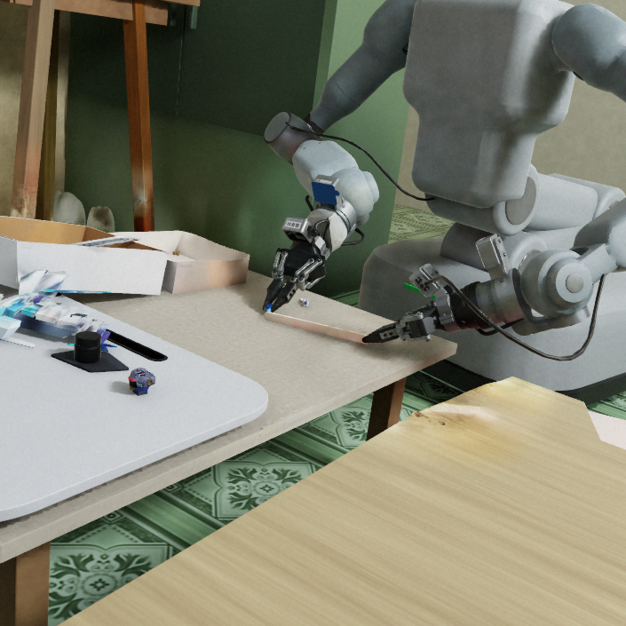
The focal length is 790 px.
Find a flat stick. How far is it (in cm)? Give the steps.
Position in the image: (328, 331)
Endpoints: (263, 315), (362, 338)
Size in pixels = sqrt((362 - 263)^2 + (338 - 315)^2) = 102 px
True size ≈ 16.6 cm
Distance = focal length * true size / size in pixels = 790 * 16.6 / 102 = 128.6 cm
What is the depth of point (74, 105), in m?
2.498
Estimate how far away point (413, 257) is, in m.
1.712
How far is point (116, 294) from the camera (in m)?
1.263
